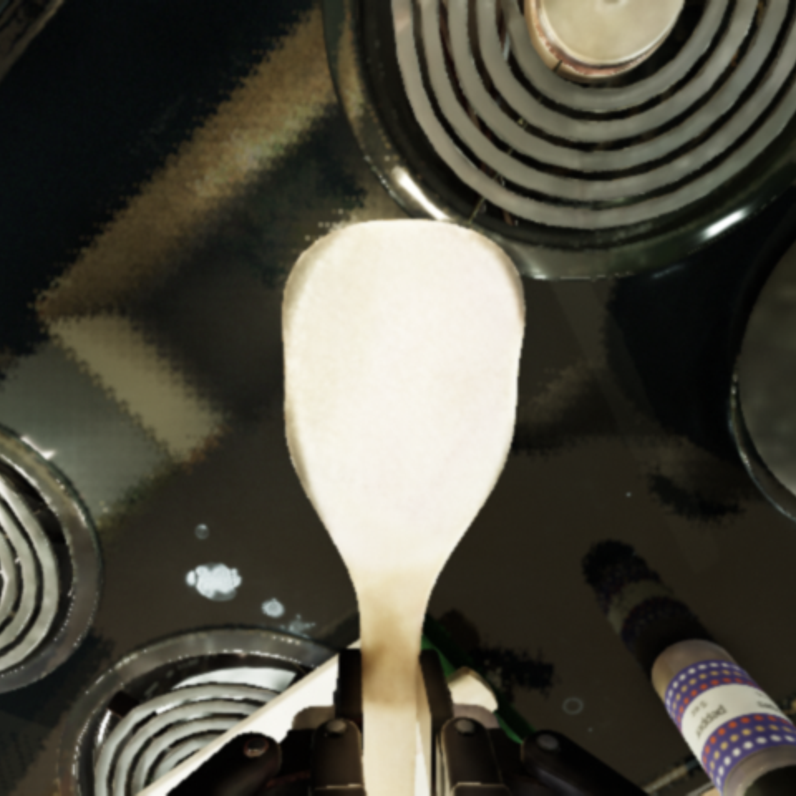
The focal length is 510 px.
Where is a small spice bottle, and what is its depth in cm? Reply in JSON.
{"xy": [748, 723], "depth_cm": 23.3}
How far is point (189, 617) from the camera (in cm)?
30.3
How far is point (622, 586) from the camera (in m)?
0.283
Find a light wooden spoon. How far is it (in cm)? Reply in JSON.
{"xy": [372, 428], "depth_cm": 14.2}
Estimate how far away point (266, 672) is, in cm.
34.3
